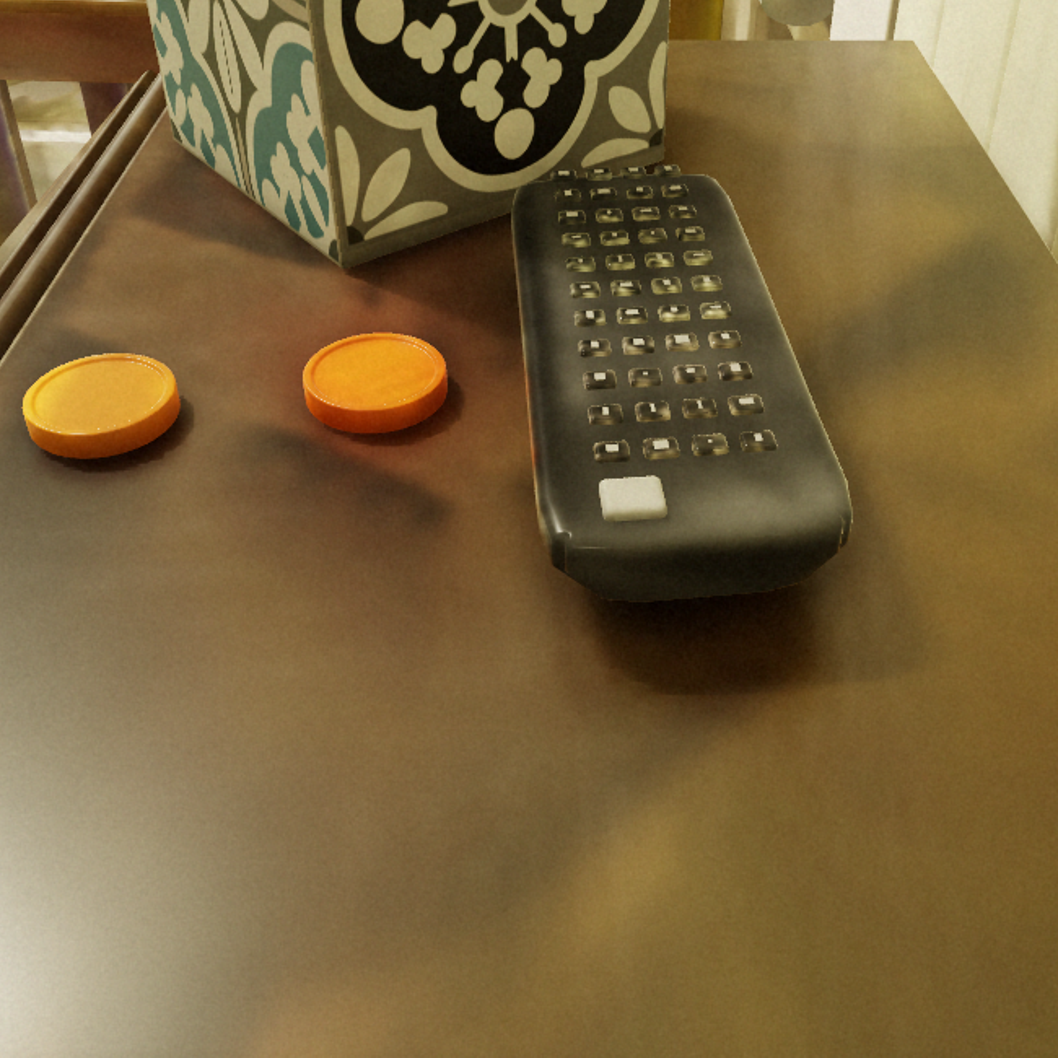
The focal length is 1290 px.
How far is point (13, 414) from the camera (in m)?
0.28
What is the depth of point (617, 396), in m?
0.25
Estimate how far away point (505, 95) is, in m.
0.34
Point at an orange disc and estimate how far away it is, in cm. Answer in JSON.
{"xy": [350, 401], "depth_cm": 27.8}
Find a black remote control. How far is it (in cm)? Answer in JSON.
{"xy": [650, 456], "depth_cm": 23.3}
